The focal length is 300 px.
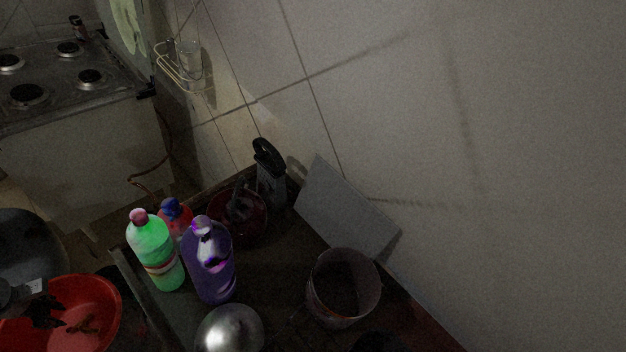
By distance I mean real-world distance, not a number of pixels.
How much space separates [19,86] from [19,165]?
284 mm

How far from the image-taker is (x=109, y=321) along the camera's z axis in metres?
1.064

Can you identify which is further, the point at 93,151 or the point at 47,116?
the point at 93,151

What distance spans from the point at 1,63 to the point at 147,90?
52.0 centimetres

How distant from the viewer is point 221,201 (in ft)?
2.805

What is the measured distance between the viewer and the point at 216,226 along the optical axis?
58.5cm

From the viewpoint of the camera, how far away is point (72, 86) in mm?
1181

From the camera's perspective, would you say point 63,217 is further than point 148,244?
Yes

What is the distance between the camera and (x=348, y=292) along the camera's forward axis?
847 millimetres

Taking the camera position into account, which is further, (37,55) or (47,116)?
(37,55)

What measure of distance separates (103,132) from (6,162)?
311 millimetres

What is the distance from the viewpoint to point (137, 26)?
3.588ft

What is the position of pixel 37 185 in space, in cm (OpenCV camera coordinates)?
(-109.9, 3.7, 120.1)

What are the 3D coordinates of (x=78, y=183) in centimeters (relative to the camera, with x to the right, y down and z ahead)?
(-103.2, 3.4, 132.3)

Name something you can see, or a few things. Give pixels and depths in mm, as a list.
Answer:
- box grater [268, 187]: 919 mm
- open cylindrical container [344, 303]: 825 mm
- light green hanging towel [124, 10]: 1089 mm
- purple bottle [200, 261]: 565 mm
- pale green bottle [143, 232]: 554 mm

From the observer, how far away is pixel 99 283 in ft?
3.381

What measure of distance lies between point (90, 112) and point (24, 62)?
1.200 feet

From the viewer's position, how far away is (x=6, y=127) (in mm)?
1001
